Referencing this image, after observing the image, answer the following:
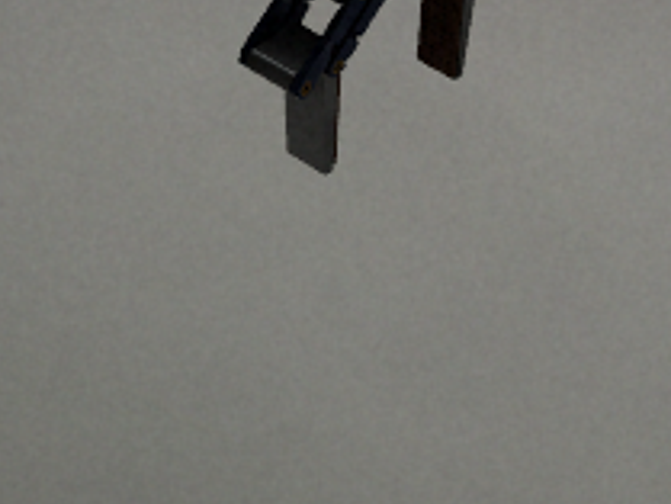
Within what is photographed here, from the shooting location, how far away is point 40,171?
140.3 centimetres

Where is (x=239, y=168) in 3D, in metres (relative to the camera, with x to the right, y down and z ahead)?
(-0.063, -0.055, 1.417)

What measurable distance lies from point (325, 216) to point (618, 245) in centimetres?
18.6

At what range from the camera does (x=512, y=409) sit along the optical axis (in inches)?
48.31

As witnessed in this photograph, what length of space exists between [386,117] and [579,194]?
0.15 metres

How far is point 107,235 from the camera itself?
4.423ft

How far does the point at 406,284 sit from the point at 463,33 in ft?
1.37

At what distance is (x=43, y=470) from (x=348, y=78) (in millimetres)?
452

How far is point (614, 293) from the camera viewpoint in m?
1.32

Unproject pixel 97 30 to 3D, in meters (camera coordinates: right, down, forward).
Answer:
(-0.170, -0.159, 1.555)

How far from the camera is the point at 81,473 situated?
1.17 m

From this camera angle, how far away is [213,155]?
1428 millimetres

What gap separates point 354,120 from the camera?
1472 mm

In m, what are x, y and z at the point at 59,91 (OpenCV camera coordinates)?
(-0.188, -0.110, 1.484)

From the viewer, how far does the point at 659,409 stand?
123.3cm

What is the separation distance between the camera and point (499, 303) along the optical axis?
1309 mm

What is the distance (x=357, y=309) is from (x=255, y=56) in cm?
47.5
